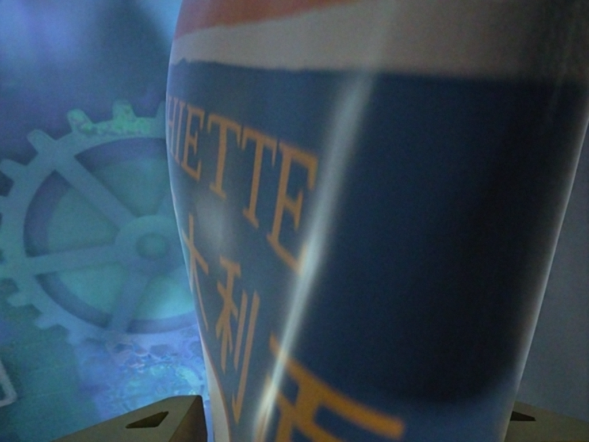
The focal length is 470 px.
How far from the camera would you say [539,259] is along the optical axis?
2.9 cm

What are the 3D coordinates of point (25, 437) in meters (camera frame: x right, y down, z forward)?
(-0.311, 0.251, 0.545)

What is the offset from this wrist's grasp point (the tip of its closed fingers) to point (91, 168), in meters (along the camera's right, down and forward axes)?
(-0.182, -0.083, 0.317)

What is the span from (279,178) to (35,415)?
611 millimetres

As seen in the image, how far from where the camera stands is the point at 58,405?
0.53 metres

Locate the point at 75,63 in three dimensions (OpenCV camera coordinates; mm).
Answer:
(-169, -122, 364)

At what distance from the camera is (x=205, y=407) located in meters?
0.59

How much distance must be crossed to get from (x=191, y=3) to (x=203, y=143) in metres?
0.03

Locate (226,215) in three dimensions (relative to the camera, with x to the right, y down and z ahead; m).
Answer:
(-0.008, -0.001, 0.059)

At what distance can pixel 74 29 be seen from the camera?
1.156 ft

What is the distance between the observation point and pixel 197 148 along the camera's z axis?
0.07 m

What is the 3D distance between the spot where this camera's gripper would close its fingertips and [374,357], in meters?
0.07

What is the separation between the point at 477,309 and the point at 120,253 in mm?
465

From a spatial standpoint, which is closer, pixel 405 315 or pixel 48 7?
pixel 405 315

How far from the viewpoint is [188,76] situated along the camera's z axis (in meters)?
0.07

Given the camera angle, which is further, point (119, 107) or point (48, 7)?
point (119, 107)

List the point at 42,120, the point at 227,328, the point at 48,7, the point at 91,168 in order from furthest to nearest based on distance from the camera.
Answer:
1. the point at 91,168
2. the point at 42,120
3. the point at 48,7
4. the point at 227,328

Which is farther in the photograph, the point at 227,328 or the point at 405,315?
the point at 227,328

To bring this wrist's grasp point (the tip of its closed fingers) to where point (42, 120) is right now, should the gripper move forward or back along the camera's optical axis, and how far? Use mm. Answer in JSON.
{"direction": "forward", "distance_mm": 288}

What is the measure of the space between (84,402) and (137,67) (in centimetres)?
38.7

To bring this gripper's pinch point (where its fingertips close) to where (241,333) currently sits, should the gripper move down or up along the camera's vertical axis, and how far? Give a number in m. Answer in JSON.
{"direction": "up", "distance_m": 0.025}

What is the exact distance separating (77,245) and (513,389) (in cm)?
46.3

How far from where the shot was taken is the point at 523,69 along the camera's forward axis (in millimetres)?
25

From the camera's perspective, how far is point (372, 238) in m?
0.03

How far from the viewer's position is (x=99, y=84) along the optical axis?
37.6cm

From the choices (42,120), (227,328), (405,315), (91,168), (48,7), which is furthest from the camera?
(91,168)
